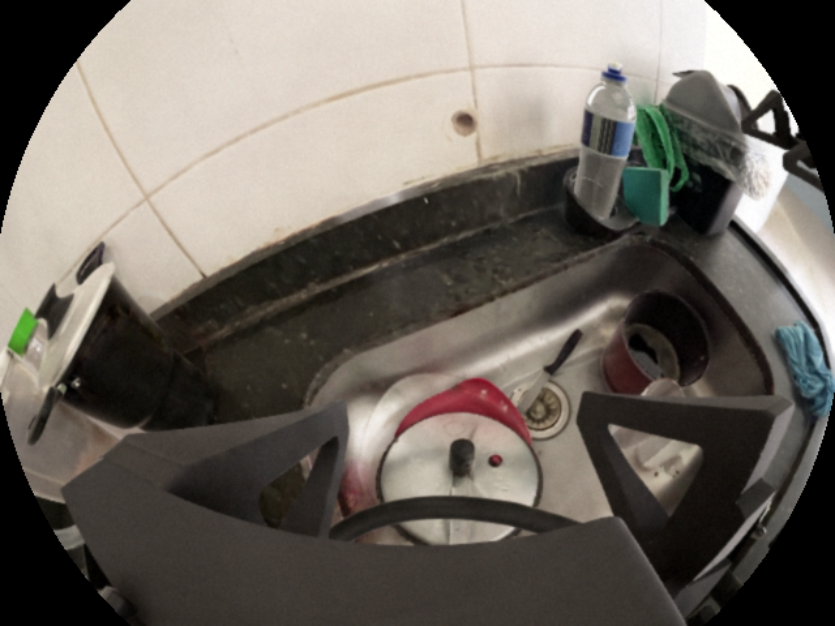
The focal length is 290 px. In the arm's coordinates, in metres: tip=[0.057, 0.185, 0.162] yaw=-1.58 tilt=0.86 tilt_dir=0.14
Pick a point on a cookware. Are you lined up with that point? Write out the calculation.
Cookware: at (88, 295)
Going straight down, the gripper lands at: (469, 469)
Error right in the picture ≈ -0.285 m
Error up in the picture ≈ 0.057 m
Picture right, in the arm's axes = (cos(yaw), sin(yaw)) = (cos(-1.58), sin(-1.58)) = (-0.009, -1.000)
Picture up, in the arm's axes = (-sin(yaw), cos(yaw)) = (1.000, -0.009)
Move = error right · picture right + error up · picture up = -0.285 · (-0.009, -1.000) + 0.057 · (1.000, -0.009) = (0.060, 0.284) m
Goal = tip + move = (0.057, 0.185) + (0.060, 0.284) = (0.117, 0.469) m
Distance to move = √(0.060² + 0.284²) = 0.290 m
Lined up (within 0.02 m)? 0.290 ≥ 0.02, so no
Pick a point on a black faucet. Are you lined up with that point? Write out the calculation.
Black faucet: at (467, 505)
Going straight down, the gripper lands at: (469, 469)
Error right in the picture ≈ -0.004 m
Error up in the picture ≈ -0.037 m
Picture right, in the arm's axes = (cos(yaw), sin(yaw)) = (cos(-1.58), sin(-1.58)) = (-0.009, -1.000)
Picture up, in the arm's axes = (-sin(yaw), cos(yaw)) = (1.000, -0.009)
Move = error right · picture right + error up · picture up = -0.004 · (-0.009, -1.000) + (-0.037) · (1.000, -0.009) = (-0.037, 0.004) m
Goal = tip + move = (0.057, 0.185) + (-0.037, 0.004) = (0.020, 0.189) m
Distance to move = √((-0.037)² + 0.004²) = 0.037 m
Lined up (within 0.02 m)? 0.037 ≥ 0.02, so no
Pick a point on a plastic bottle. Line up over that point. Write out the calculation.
Plastic bottle: at (600, 119)
Going straight down, the gripper lands at: (469, 469)
Error right in the picture ≈ 0.175 m
Error up in the picture ≈ 0.260 m
Picture right, in the arm's axes = (cos(yaw), sin(yaw)) = (cos(-1.58), sin(-1.58)) = (-0.009, -1.000)
Picture up, in the arm's axes = (-sin(yaw), cos(yaw)) = (1.000, -0.009)
Move = error right · picture right + error up · picture up = 0.175 · (-0.009, -1.000) + 0.260 · (1.000, -0.009) = (0.258, -0.177) m
Goal = tip + move = (0.057, 0.185) + (0.258, -0.177) = (0.315, 0.008) m
Distance to move = √(0.258² + (-0.177)²) = 0.313 m
Lined up before the move (within 0.02 m)? 0.313 ≥ 0.02, so no
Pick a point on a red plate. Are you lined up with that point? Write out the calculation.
Red plate: at (483, 404)
Going straight down, the gripper lands at: (469, 469)
Error right in the picture ≈ 0.025 m
Error up in the picture ≈ 0.095 m
Picture right, in the arm's axes = (cos(yaw), sin(yaw)) = (cos(-1.58), sin(-1.58)) = (-0.009, -1.000)
Picture up, in the arm's axes = (-sin(yaw), cos(yaw)) = (1.000, -0.009)
Move = error right · picture right + error up · picture up = 0.025 · (-0.009, -1.000) + 0.095 · (1.000, -0.009) = (0.095, -0.026) m
Goal = tip + move = (0.057, 0.185) + (0.095, -0.026) = (0.152, 0.159) m
Distance to move = √(0.095² + (-0.026)²) = 0.098 m
Lined up (within 0.02 m)? 0.098 ≥ 0.02, so no
